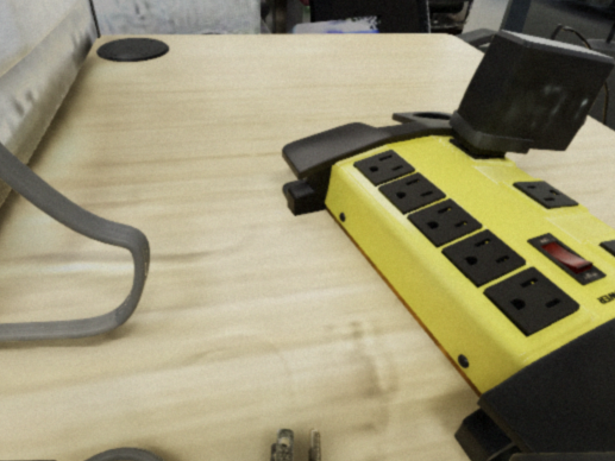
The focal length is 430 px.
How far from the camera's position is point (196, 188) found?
0.307 meters

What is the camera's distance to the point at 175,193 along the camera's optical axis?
30.1 cm

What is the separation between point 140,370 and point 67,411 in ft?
0.105

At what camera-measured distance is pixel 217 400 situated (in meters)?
0.183

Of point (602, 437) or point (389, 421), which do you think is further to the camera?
point (389, 421)

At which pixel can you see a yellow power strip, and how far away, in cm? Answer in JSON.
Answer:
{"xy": [520, 324], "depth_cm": 17.1}

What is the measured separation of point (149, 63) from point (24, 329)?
396mm

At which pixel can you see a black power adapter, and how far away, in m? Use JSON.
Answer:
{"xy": [551, 83], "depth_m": 0.253}

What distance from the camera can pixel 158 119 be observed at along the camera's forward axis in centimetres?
38.7

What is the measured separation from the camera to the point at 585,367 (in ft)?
0.514

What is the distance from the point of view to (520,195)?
0.794ft

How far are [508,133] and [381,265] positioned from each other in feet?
0.375

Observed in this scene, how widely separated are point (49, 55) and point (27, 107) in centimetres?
7.2

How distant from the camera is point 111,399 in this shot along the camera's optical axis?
18.0 centimetres

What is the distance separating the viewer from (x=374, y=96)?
457mm

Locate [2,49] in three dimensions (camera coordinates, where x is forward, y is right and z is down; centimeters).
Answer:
(24.9, -17.5, -10.4)

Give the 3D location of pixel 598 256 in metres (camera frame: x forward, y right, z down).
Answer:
(0.207, 0.139, 0.012)

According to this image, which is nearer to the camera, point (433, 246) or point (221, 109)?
point (433, 246)

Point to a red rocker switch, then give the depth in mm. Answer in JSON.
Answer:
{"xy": [559, 252], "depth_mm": 206}

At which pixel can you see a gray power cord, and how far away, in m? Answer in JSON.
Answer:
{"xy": [37, 195], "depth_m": 0.148}

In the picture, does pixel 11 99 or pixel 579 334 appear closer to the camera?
pixel 579 334
